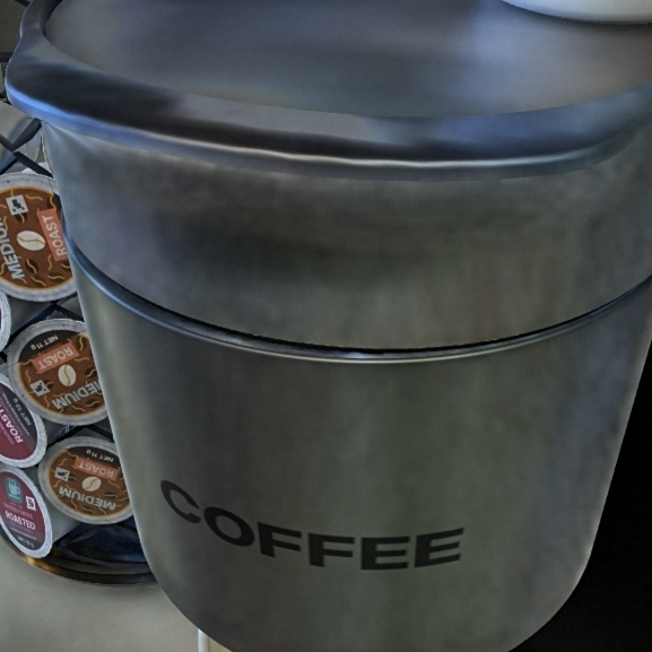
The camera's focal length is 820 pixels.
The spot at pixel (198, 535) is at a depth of 0.158 metres.
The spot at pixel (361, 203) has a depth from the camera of 0.100 metres.
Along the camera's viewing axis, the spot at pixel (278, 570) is 0.152 metres out.
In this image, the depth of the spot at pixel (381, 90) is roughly 0.107 metres.
